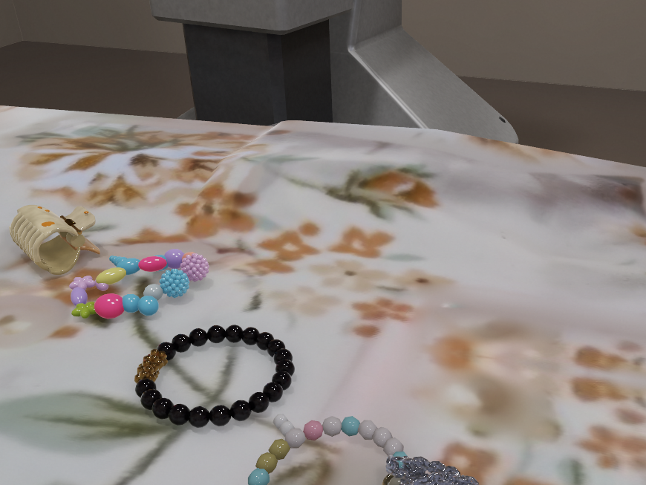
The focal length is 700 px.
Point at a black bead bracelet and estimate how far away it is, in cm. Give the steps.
Location: (145, 392)
Opposite edges: (135, 389), (293, 363)
Apparent span = √((293 - 135)² + (389 - 363)²) = 160 px
Real span ≈ 6.1 cm
Distance = focal length · real span / apparent span = 700 · 6.1 / 160 = 26.7 cm
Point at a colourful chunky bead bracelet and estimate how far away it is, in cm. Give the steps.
Location: (113, 301)
Opposite edges: (71, 292), (204, 277)
Apparent span = √((204 - 71)² + (292 - 277)²) = 134 px
Real span ≈ 6.1 cm
Distance = focal length · real span / apparent span = 700 · 6.1 / 134 = 31.9 cm
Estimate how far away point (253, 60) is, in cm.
72.7
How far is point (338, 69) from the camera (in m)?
0.90
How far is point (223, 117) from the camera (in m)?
0.78
